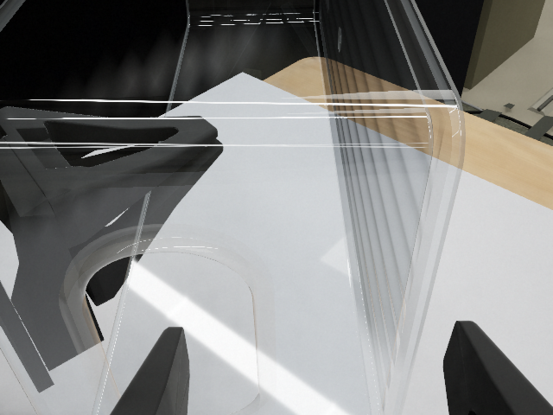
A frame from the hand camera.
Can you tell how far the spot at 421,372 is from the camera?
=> approx. 30.2 cm
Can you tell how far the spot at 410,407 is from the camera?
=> approx. 28.7 cm
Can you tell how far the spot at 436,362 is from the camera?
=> approx. 30.6 cm
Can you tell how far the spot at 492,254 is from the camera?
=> approx. 36.5 cm
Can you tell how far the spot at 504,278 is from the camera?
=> approx. 35.0 cm
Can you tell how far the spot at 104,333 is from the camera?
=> approx. 32.1 cm
